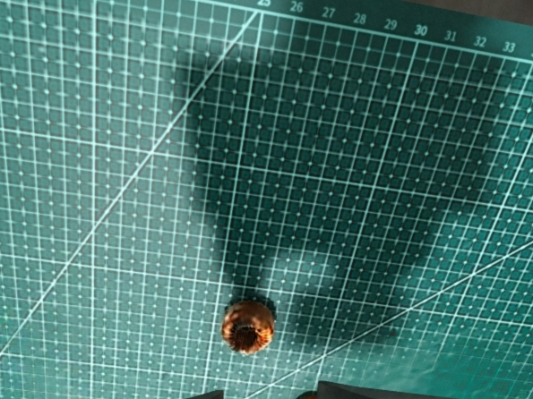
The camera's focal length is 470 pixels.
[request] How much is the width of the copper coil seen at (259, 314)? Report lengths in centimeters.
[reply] To fit around the copper coil seen at (259, 314), the fingers should spread 2.1 centimeters.
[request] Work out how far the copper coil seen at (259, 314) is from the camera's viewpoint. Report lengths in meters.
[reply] The range from the camera to the copper coil seen at (259, 314) is 0.186 meters.
